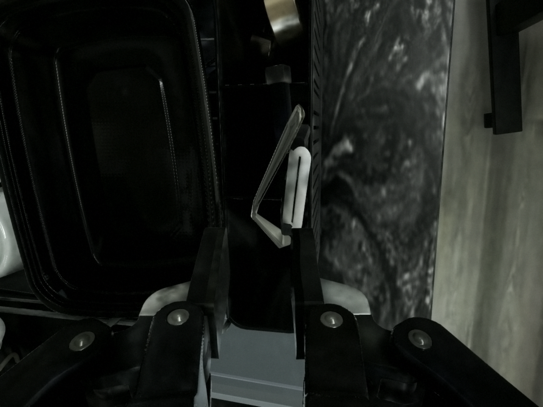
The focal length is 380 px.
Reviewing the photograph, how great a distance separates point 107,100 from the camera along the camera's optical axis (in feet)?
0.947

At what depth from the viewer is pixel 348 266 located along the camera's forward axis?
16.30 inches

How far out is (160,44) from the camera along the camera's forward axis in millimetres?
276

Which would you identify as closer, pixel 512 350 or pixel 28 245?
pixel 28 245

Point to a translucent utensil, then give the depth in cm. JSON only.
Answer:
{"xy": [267, 179], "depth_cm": 21.8}

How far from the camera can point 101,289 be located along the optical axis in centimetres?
28.9

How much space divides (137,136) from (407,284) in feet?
1.010

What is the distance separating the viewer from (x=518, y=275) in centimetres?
122.6

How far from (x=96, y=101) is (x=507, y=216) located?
1.268 m

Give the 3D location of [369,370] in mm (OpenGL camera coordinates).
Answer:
(22, -37, -84)

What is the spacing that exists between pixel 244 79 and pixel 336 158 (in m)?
0.140

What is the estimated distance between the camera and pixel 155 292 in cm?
10.4

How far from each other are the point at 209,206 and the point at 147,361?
7.04 inches

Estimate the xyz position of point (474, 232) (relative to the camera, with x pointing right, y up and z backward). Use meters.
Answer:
(0.656, -0.093, -1.223)

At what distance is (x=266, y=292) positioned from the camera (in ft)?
1.059

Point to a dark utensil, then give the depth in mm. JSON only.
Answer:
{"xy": [278, 76], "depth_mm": 195}

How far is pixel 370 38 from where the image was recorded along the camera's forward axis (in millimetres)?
362

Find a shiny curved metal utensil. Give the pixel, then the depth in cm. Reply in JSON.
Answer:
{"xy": [281, 18], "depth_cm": 25.9}

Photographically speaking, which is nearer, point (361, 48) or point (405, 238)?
point (361, 48)

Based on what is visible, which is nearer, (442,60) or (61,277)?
(61,277)
